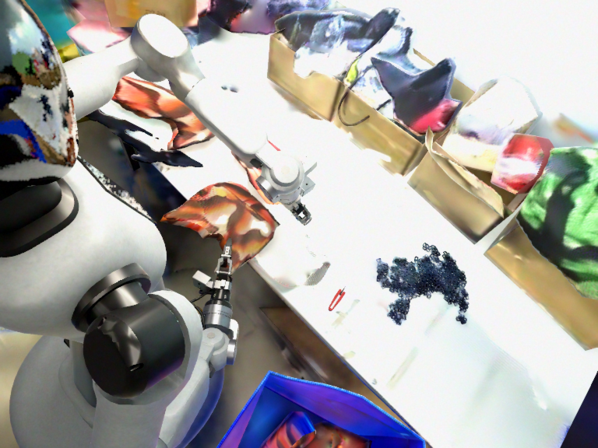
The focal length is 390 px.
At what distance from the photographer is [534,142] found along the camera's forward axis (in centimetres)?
107.3

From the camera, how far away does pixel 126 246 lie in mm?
492

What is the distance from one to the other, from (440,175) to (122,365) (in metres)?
1.042

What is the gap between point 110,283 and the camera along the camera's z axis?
0.466 metres

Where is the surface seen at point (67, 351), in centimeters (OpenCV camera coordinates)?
(-70.0, 38.5, 118.4)

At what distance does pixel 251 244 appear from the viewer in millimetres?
1090

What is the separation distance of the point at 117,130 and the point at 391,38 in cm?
93.4

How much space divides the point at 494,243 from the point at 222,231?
2.720ft

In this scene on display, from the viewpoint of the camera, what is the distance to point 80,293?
45.4 cm

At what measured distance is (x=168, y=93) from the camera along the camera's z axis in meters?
1.286

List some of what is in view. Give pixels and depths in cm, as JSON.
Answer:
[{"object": "dark pouch", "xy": [416, 93], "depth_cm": 120.4}]

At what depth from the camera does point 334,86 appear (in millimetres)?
1284

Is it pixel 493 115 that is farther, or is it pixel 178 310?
pixel 493 115

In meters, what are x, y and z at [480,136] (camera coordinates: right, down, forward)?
(0.525, -0.254, 1.136)

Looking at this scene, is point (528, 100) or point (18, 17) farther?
point (528, 100)

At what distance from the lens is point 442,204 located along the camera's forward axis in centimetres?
125.6

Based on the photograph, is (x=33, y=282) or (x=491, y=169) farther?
(x=491, y=169)

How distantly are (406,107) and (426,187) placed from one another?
0.855ft
